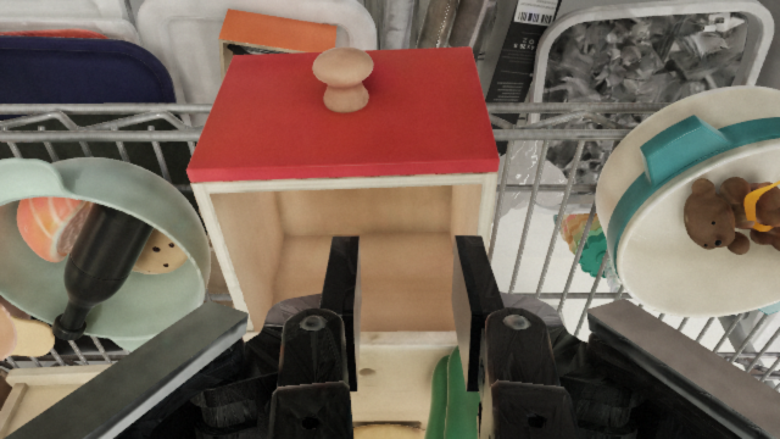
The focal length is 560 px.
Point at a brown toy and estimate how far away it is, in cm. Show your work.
Location: (719, 221)
Edge pixels: (731, 177), (731, 252)
Size in the image = 252 − 177 = 75 px
Real size ≈ 4.5 cm
Distance = focal length × real size / size in the image = 560 × 4.5 / 75 = 33.6 cm
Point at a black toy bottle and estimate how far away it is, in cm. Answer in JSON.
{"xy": [99, 243], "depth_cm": 29.3}
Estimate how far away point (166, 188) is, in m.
0.304
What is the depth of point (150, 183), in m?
0.295
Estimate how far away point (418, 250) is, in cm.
33.2
